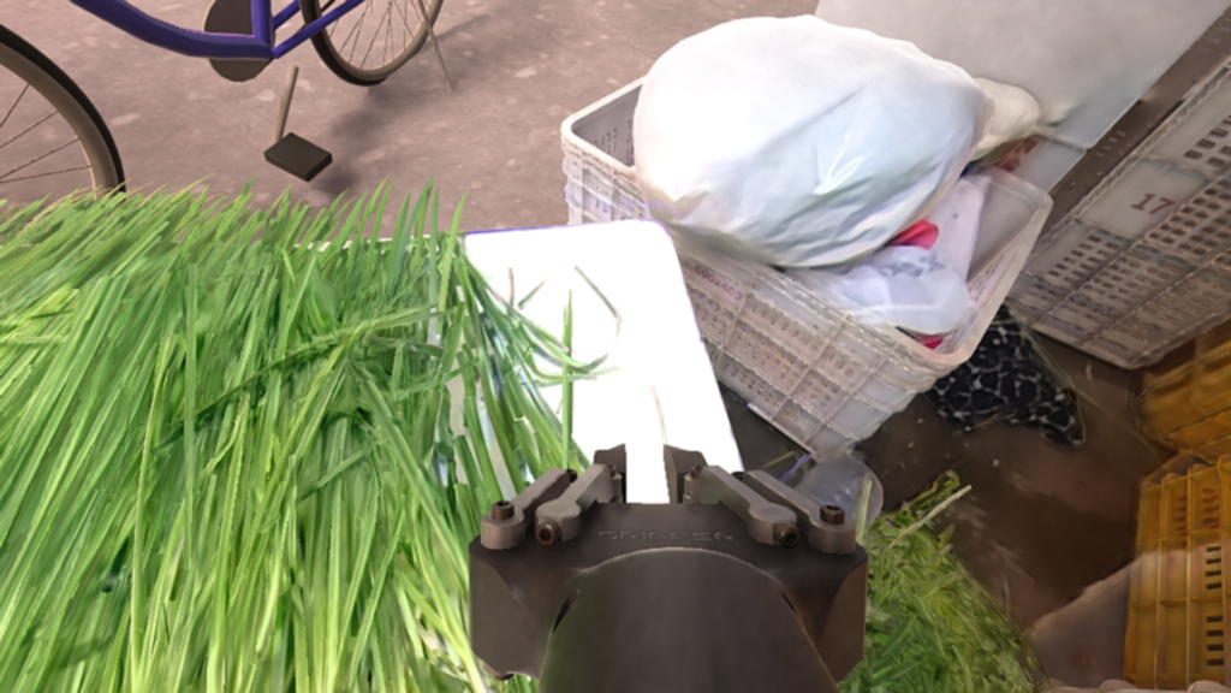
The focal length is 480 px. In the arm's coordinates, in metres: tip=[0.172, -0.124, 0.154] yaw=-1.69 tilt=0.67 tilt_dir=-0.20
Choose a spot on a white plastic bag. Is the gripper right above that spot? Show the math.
White plastic bag: at (869, 122)
Where the gripper would land: (626, 515)
Gap right in the image ≈ 0.198 m
Gap up in the image ≈ 0.300 m
Image right, in the arm's axes = (cos(yaw), sin(yaw)) = (cos(-1.69), sin(-1.69)) = (-0.119, -0.993)
Image up, in the arm's axes = (-sin(yaw), cos(yaw)) = (0.993, -0.119)
Move = gap right × image right + gap up × image up = 0.198 × (-0.119, -0.993) + 0.300 × (0.993, -0.119) = (0.274, -0.232) m
Goal = tip + move = (0.172, -0.124) + (0.274, -0.232) = (0.446, -0.356) m
Length of the move = √(0.274² + (-0.232)²) = 0.359 m
Lined up (within 0.02 m)? 0.359 ≥ 0.02, so no
